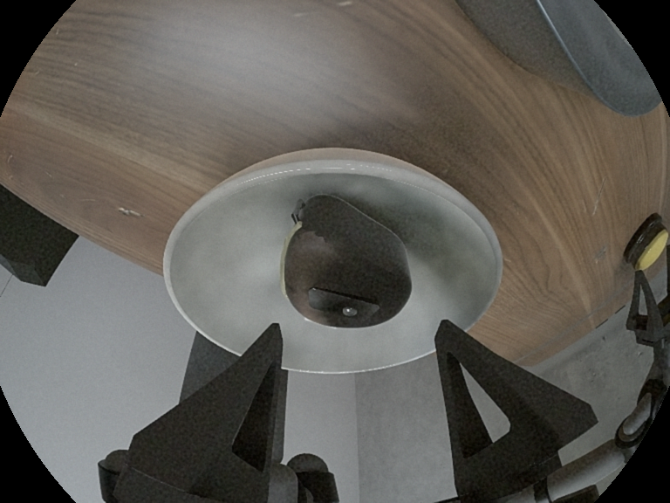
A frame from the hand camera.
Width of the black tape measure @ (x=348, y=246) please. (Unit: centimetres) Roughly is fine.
6 centimeters

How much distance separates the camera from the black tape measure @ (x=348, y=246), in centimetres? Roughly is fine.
10 centimeters

